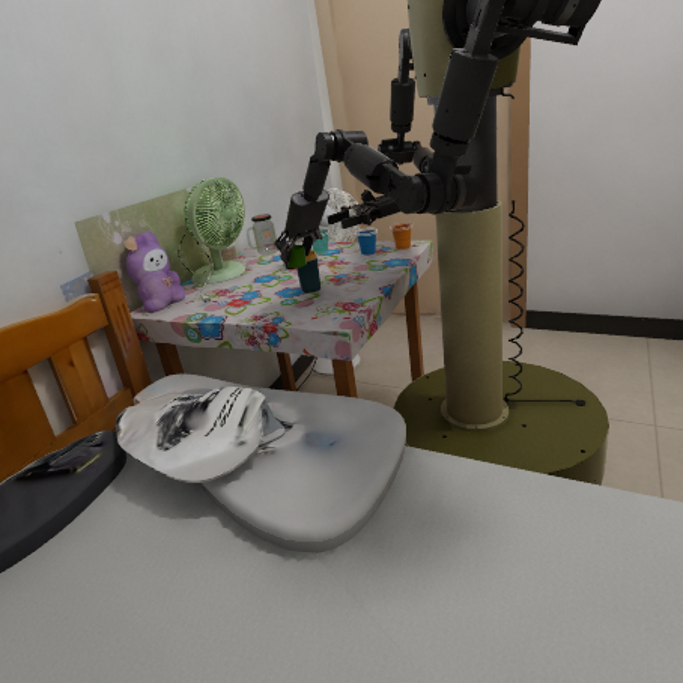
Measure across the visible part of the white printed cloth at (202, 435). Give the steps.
Real size ≈ 31.6 cm
Opposite edges: (119, 444), (263, 429)
Size in the image = √((263 − 119)² + (444 − 429)²) = 145 px
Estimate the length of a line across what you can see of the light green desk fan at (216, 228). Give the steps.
Real size ≈ 32.9 cm
Opposite edges: (210, 179), (223, 281)
Size in the image = √((223 − 210)² + (281 − 179)²) = 103 px
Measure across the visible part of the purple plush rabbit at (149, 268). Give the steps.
Real size ≈ 22.0 cm
Opposite edges: (135, 236), (167, 305)
Size in the image = √((167 − 135)² + (305 − 236)²) = 76 px
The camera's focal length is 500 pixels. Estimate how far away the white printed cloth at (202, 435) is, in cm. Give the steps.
Distance from the camera = focal length × real size / size in the image = 500 × 31.6 / 145 = 109.0 cm
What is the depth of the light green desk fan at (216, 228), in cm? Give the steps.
Distance from the camera = focal length × real size / size in the image = 500 × 32.9 / 103 = 159.7 cm
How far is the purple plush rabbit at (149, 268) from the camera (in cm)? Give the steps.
Distance from the camera = focal length × real size / size in the image = 500 × 22.0 / 76 = 144.7 cm
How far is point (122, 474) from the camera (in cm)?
110.9
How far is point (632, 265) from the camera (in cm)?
226.1
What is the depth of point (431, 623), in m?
0.707
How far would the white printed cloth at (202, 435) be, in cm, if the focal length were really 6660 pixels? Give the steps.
Distance from the camera = focal length × real size / size in the image = 6660 × 31.6 / 145 = 1451.4 cm
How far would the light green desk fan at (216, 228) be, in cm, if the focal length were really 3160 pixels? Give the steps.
Distance from the camera = focal length × real size / size in the image = 3160 × 32.9 / 103 = 1009.4 cm
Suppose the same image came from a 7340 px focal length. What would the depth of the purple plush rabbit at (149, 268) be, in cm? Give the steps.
Distance from the camera = focal length × real size / size in the image = 7340 × 22.0 / 76 = 2124.7 cm
